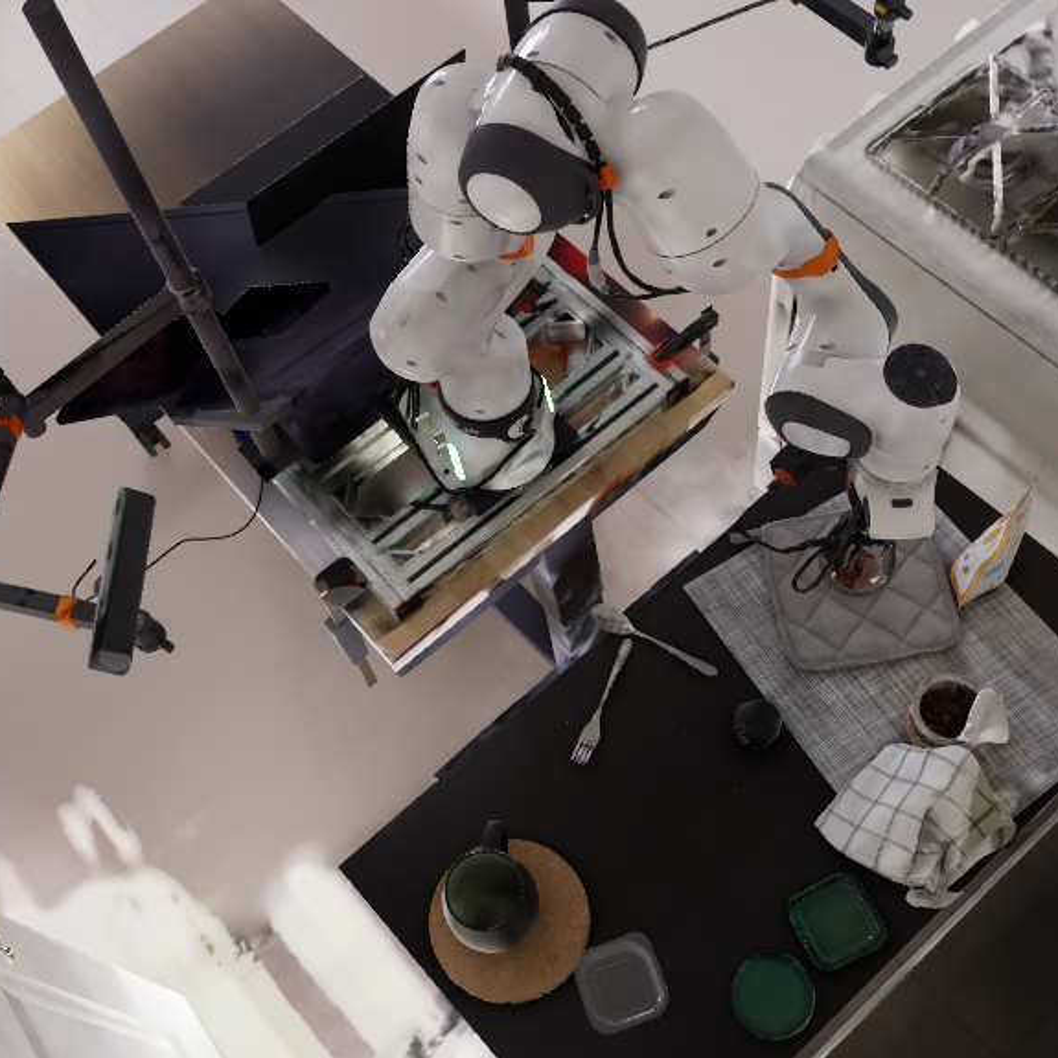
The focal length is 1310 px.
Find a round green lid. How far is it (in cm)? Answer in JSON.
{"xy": [759, 1000], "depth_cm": 142.1}
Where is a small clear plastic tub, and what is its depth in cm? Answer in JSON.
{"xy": [609, 970], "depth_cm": 145.3}
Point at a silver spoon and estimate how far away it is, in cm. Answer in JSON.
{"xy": [611, 615], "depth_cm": 163.9}
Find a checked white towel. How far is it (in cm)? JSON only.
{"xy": [904, 803], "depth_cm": 143.9}
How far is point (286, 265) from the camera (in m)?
1.786
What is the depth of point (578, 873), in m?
1.507
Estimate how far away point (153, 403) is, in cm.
169.2
